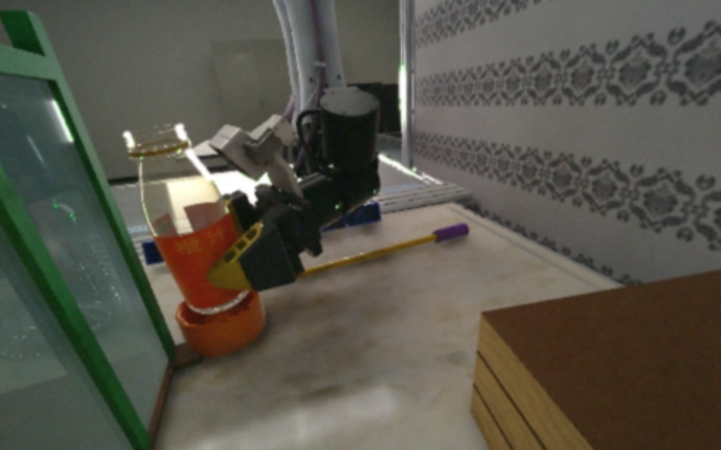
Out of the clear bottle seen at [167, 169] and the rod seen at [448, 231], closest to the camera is the clear bottle.
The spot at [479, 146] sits 591 mm from the camera.
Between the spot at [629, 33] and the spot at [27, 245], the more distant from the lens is the spot at [629, 33].
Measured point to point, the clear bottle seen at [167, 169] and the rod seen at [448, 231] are 340 mm apart.
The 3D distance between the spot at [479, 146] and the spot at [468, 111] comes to 79 mm.
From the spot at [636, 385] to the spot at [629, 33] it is 387 mm.
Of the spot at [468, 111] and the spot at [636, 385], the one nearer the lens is the spot at [636, 385].
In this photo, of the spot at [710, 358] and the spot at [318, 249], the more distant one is the spot at [318, 249].
